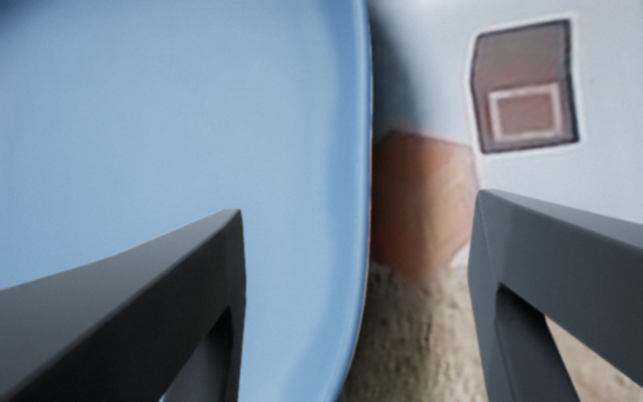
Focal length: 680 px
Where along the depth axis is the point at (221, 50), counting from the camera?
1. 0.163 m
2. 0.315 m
1. 0.163 m
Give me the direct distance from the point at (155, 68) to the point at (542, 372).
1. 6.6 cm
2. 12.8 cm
2. 12.8 cm
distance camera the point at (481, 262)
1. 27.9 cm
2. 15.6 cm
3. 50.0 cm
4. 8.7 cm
4. 8.7 cm
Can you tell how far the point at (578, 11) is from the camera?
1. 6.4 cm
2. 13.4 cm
2. 13.4 cm
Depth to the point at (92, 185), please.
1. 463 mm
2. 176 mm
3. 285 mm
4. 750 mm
2. 176 mm
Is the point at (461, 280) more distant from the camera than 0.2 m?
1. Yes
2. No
2. No
